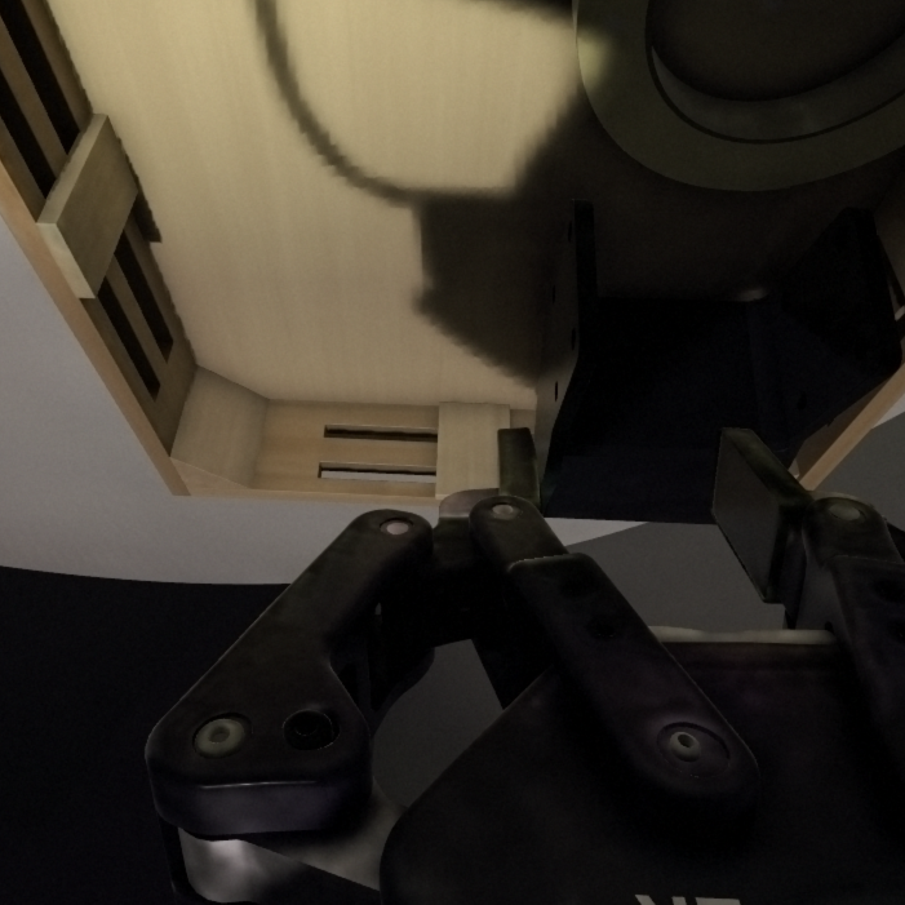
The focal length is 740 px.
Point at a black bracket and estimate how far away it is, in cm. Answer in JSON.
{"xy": [600, 402], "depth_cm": 27.0}
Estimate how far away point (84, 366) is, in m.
0.344
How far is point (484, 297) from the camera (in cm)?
29.2
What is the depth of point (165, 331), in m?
0.303
